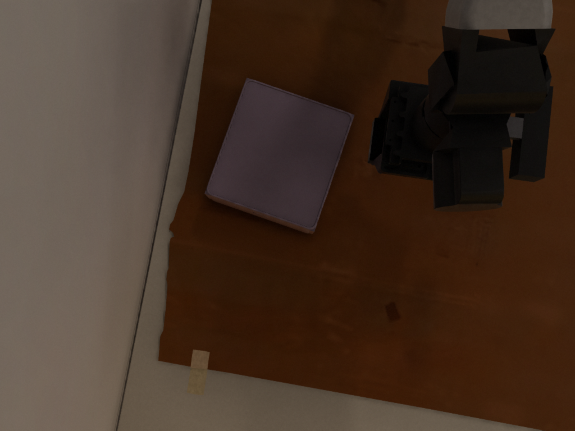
straight-line distance point x=488, y=379 to the light purple box at x=252, y=170 (inches):
16
Euclidean point x=164, y=101–point x=523, y=313 (inches):
20
point-to-point distance point x=24, y=420–point x=482, y=38 (inches):
17
depth at point x=281, y=164 (inches):
30
